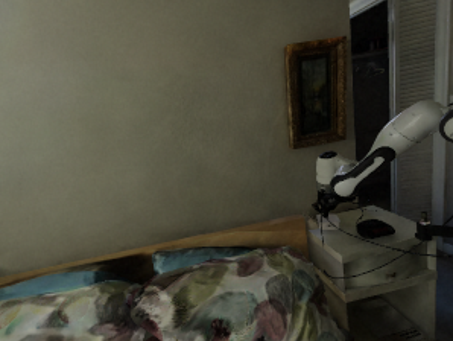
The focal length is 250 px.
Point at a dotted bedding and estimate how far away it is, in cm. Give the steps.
Pixel: (280, 283)
Endpoints: (130, 315), (313, 296)
Size in the image = √((313 - 130)² + (315 - 296)²) = 184 px
Actual size ≈ 73.9 cm
Depth = focal length × actual size / size in the image = 250 × 73.9 / 184 = 100.4 cm
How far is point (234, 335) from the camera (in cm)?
91.3
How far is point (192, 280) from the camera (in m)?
1.03
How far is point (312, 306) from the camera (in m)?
0.98
